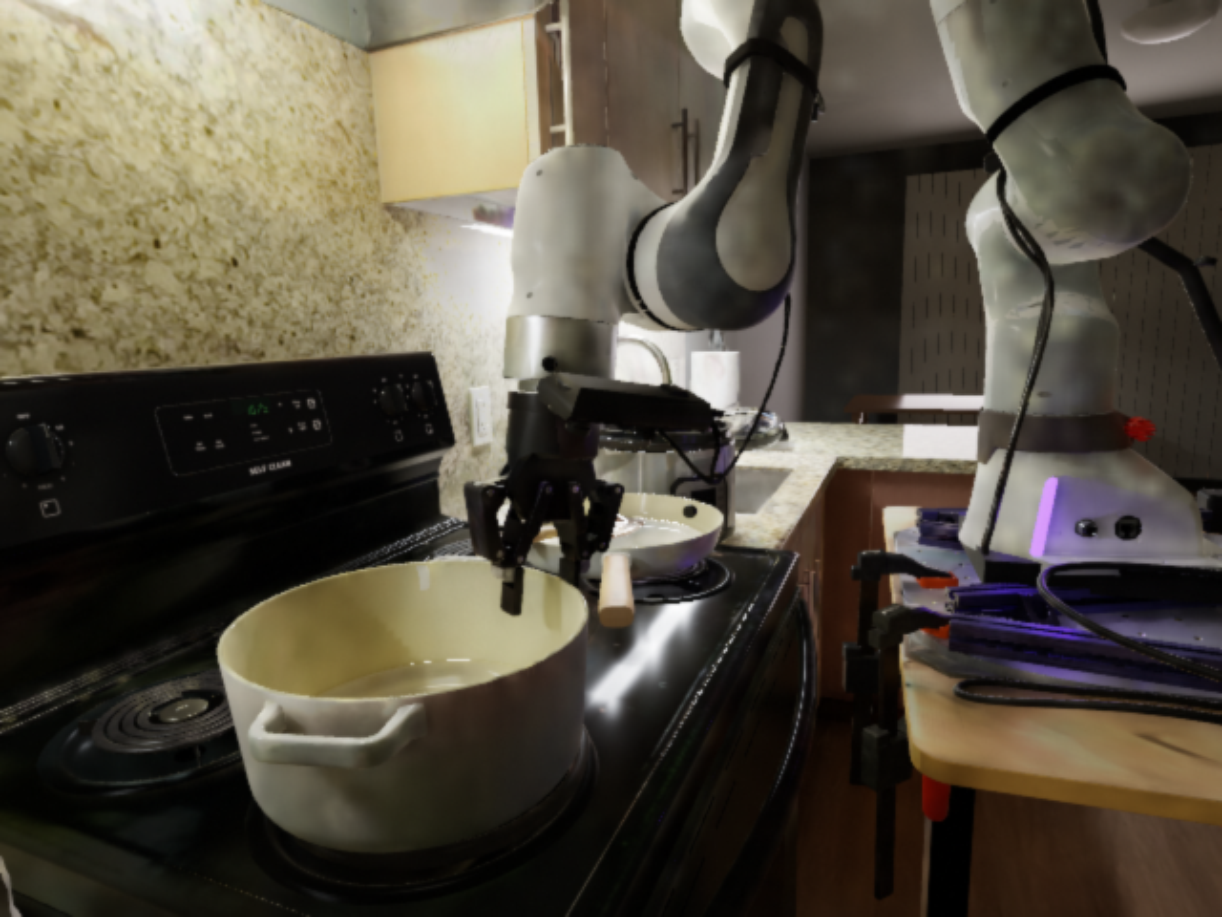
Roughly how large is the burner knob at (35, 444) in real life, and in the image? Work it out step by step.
Physical size ≈ 4.3 cm
Edge pixels: (35, 426), (35, 475)
Size in the image = 475 - 426 = 49 px
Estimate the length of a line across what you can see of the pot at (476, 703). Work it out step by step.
Physical size ≈ 20.3 cm
Edge pixels: (239, 740), (585, 670)
Size in the image = sqrt((585 - 239)^2 + (740 - 670)^2) = 353 px
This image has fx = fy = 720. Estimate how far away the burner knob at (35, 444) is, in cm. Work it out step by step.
Distance = focal length * physical size / size in the image = 720 * 4.3 / 49 = 63.2 cm
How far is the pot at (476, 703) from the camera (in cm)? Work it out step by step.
Distance = focal length * physical size / size in the image = 720 * 20.3 / 353 = 41.4 cm
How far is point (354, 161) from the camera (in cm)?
112.5
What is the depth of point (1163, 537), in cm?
66.2
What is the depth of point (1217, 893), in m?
1.548
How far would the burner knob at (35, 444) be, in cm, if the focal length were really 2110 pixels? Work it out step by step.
Distance = focal length * physical size / size in the image = 2110 * 4.3 / 49 = 185.2 cm
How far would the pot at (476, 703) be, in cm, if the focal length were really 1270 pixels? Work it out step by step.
Distance = focal length * physical size / size in the image = 1270 * 20.3 / 353 = 73.0 cm
